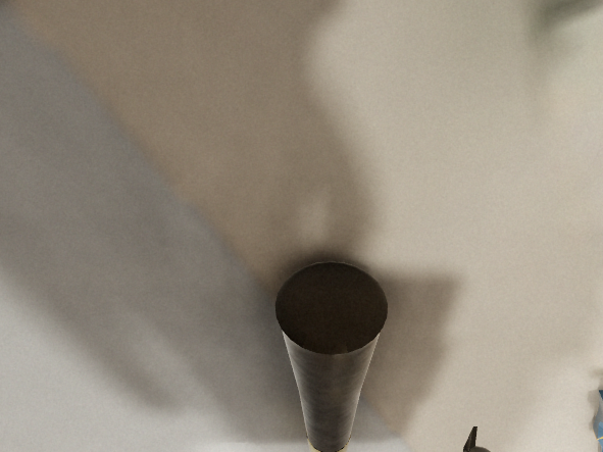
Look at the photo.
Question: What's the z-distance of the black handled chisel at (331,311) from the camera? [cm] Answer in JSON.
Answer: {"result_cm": 8.7}

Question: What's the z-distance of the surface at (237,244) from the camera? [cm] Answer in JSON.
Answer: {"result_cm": 9.4}

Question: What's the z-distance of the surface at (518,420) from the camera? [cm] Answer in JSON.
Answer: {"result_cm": 13.6}

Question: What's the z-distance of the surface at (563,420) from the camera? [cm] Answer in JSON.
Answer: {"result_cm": 13.6}

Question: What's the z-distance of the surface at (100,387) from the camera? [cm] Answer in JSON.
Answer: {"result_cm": 12.8}

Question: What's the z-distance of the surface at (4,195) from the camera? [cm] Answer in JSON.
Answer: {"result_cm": 8.7}

